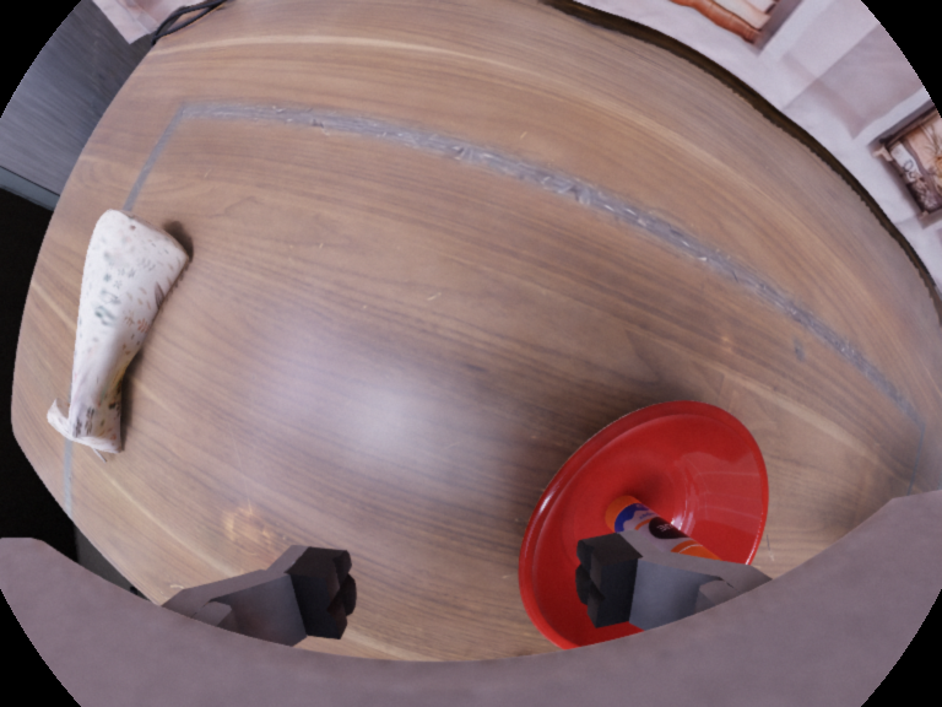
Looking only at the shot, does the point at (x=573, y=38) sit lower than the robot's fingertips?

No.

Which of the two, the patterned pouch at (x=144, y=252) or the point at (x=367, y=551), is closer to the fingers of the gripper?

It's the point at (x=367, y=551).

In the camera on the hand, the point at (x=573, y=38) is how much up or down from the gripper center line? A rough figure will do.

14 inches up.

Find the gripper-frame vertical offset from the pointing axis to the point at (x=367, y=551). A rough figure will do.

It's 3 inches down in the gripper's frame.

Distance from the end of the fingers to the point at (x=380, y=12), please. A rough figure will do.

Close to 16 inches.

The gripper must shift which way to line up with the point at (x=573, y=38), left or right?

I'd say right.

